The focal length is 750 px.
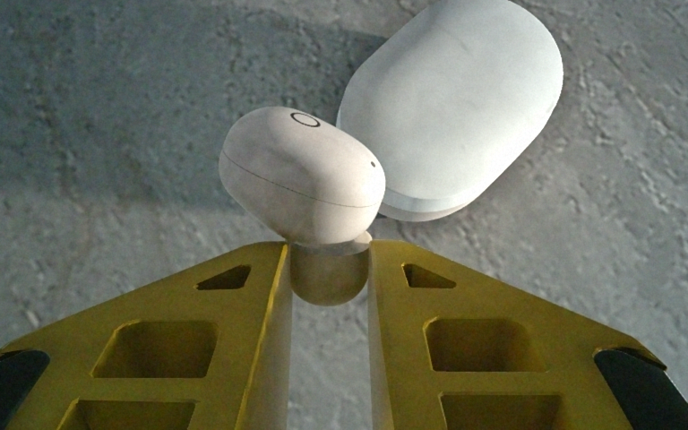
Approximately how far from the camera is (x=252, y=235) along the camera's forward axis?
7.29 inches

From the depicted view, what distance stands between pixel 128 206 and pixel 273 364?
0.375 feet

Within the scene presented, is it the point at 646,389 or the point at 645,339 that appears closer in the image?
the point at 646,389

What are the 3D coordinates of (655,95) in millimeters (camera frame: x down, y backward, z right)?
(-33, -205, 85)

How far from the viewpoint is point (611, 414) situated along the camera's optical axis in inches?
2.47

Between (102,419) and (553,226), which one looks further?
(553,226)

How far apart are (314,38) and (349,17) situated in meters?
0.012

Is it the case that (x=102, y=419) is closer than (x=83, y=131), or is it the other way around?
(x=102, y=419)

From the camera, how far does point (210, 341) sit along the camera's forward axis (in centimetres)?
8.0

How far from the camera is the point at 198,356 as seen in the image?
8.2cm

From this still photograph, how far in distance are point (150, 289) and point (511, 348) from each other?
4.0 centimetres

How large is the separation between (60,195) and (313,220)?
0.379 ft

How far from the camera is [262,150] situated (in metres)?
0.090

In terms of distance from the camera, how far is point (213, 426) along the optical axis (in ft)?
0.202

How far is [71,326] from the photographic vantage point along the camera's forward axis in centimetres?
7.6

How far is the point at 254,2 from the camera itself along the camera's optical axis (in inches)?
8.11

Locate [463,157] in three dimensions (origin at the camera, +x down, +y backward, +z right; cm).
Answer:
(-1.3, -16.6, 2.6)

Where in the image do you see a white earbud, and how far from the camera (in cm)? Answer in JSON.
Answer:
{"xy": [345, 187], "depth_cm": 8.9}
